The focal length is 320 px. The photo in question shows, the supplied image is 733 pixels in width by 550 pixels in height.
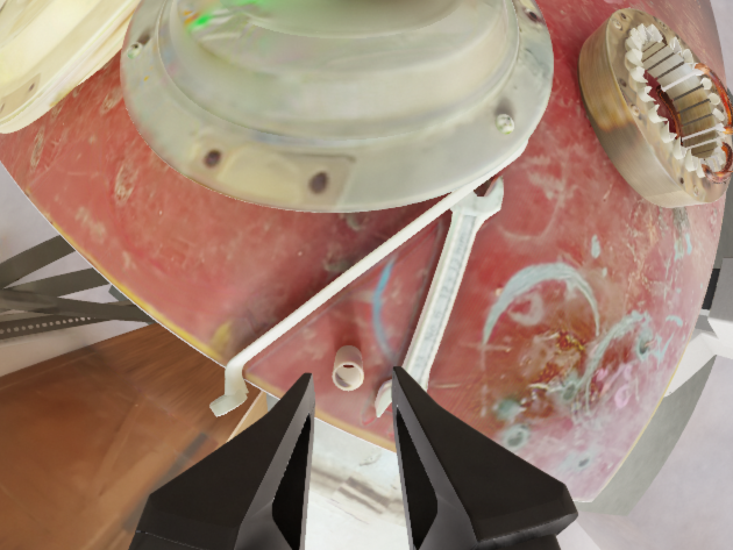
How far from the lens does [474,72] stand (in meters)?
0.093

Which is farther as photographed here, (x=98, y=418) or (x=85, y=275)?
(x=85, y=275)

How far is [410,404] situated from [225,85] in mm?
112

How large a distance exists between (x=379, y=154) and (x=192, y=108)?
0.070 metres

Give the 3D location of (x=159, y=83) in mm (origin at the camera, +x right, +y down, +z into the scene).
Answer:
(-81, -75, 90)

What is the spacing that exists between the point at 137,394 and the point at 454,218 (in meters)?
0.721

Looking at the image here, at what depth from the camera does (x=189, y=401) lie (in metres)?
0.619

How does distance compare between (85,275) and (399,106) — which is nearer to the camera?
(399,106)

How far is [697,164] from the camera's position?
108 millimetres

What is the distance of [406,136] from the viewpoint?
0.100 meters

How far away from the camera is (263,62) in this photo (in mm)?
78

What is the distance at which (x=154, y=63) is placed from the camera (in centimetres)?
8.9

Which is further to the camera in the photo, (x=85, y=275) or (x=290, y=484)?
(x=85, y=275)

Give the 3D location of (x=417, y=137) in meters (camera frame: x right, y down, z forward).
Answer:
(0.017, -0.047, 0.101)

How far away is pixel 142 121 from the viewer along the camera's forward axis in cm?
9.2

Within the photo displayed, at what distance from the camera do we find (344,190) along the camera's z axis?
101 mm
